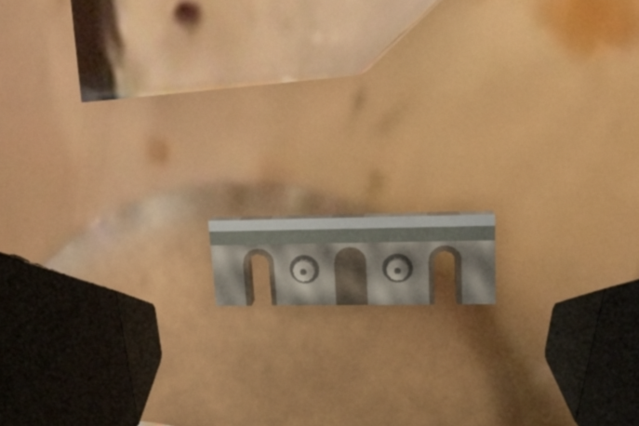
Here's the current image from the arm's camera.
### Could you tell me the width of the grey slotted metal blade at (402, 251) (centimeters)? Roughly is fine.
3

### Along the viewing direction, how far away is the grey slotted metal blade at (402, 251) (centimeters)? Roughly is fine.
17

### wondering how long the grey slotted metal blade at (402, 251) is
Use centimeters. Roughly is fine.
8

